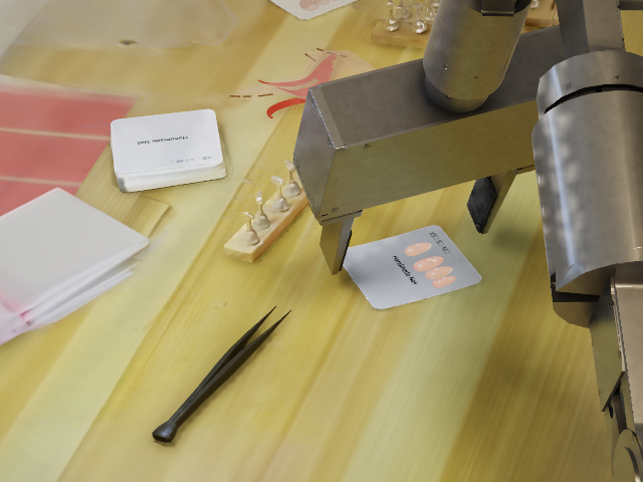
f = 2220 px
**Can you estimate how far the black tweezers at (167, 435) is from the nail holder at (284, 206)?
(A) 0.24 m
(B) 0.11 m**
A

**What depth would a depth sensor at the camera report for the white nail display card at (407, 278)?
(A) 0.32 m
(B) 2.93 m
(C) 0.67 m
(D) 1.40 m**
D

**Identify the one closer to the camera: the point at (417, 456) or the nail holder at (284, 206).
(A) the point at (417, 456)
(B) the nail holder at (284, 206)**
A

**Depth difference? the point at (106, 56) vs. the black tweezers at (167, 435).
(A) 0.41 m
(B) 0.29 m**
A

**Find which of the point at (581, 186) and the point at (105, 394) lies farther from the camera.
(A) the point at (105, 394)
(B) the point at (581, 186)**
A

**How distant is the white nail display card at (407, 278) from the point at (235, 93)?
(A) 0.28 m
(B) 0.39 m**
A

**Camera-to-point at (235, 93) range?
(A) 1.62 m
(B) 2.71 m**
A

**Compute the depth of the point at (601, 225) in camera coordinates.
(A) 1.71 m
(B) 0.36 m
(C) 1.02 m
(D) 0.61 m**
C

